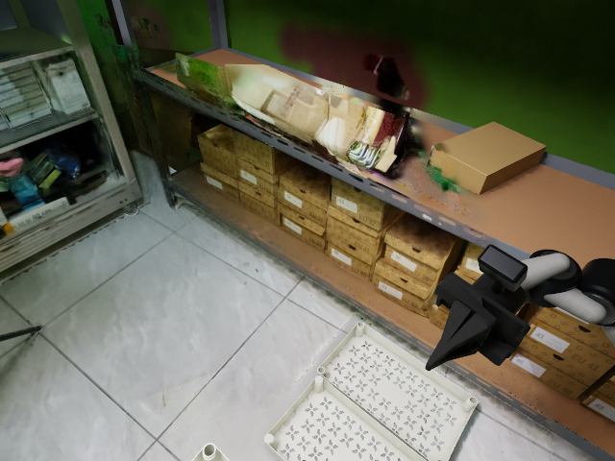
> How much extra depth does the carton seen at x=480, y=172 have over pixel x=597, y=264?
It's 29.2 centimetres farther away.
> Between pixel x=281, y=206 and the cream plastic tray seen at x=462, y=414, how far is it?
Just about 74.5 centimetres.
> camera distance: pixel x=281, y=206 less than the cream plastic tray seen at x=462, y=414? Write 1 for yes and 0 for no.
0
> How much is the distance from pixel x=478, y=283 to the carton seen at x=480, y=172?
They're about 36.6 centimetres apart.
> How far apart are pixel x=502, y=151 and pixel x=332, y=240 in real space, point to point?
Approximately 49.2 centimetres.
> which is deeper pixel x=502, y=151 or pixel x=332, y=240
The farther one is pixel x=332, y=240.
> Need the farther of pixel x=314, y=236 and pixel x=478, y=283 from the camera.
Probably pixel x=314, y=236.
